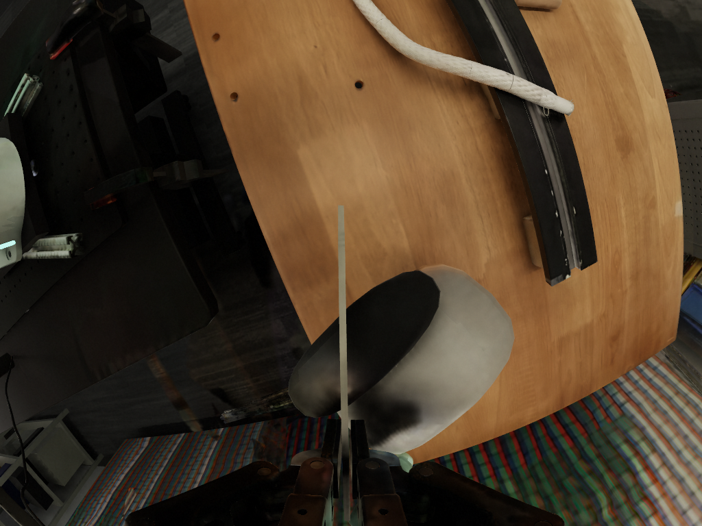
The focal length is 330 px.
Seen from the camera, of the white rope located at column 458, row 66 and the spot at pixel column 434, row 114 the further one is the spot at pixel column 434, row 114.
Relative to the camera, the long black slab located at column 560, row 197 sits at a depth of 28 centimetres.
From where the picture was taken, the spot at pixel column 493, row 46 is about 23 centimetres away.
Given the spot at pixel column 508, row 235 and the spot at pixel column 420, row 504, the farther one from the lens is the spot at pixel column 508, row 235.
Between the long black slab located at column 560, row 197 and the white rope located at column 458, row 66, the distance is 16 centimetres.
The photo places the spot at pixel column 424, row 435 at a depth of 16 centimetres.
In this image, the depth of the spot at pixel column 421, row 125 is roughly 31 centimetres.
